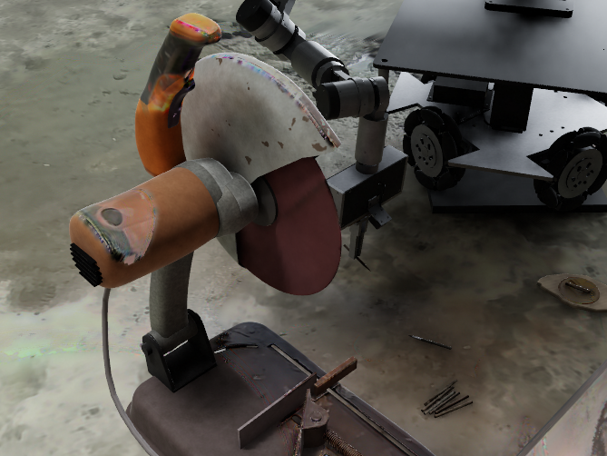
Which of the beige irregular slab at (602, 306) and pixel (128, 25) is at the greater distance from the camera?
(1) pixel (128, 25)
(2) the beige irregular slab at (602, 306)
1

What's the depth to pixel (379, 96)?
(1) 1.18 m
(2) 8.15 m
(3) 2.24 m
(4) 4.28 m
1

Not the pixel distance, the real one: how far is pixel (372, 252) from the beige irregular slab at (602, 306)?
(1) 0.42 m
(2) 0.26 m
1

